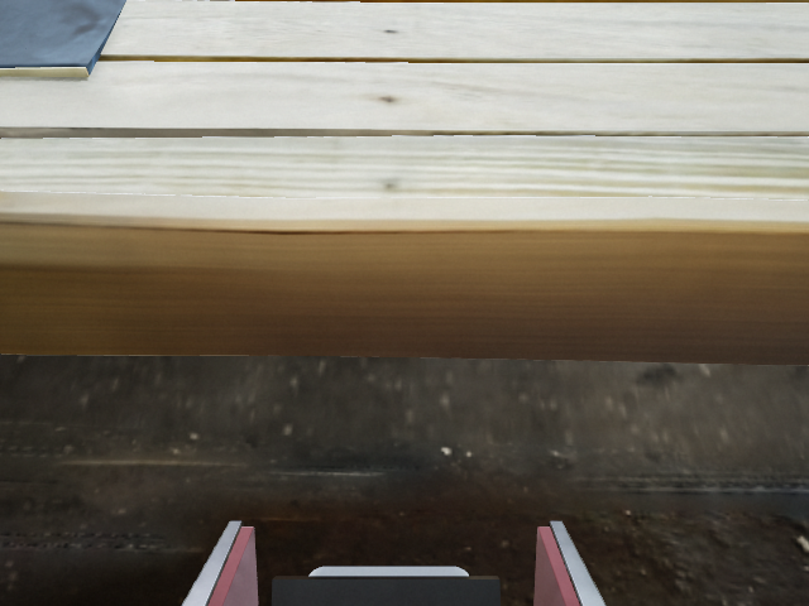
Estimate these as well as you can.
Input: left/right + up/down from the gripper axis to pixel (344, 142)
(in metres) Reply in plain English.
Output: To center pixel (344, 142) on the tool axis, the gripper moves 0.031 m to the left and 0.108 m up.
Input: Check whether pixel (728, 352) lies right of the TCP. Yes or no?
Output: Yes
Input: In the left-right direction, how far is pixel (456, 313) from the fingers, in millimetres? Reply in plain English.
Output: The left/right gap between the gripper fingers and pixel (456, 313) measures 31 mm to the right.
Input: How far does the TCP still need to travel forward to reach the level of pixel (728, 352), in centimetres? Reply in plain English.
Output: The along-axis distance from the fingertips to pixel (728, 352) works out to 22.8 cm.
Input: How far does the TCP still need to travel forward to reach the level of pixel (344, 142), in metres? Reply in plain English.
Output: The fingertips would draw level with pixel (344, 142) after a forward move of 0.236 m.
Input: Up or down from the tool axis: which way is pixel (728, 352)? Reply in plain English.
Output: For pointing at pixel (728, 352), the required vertical shift in the gripper's frame is down.
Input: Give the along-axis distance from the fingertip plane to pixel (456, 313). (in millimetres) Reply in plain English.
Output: Only counting the approach direction, pixel (456, 313) is forward of the fingertip plane by 205 mm.
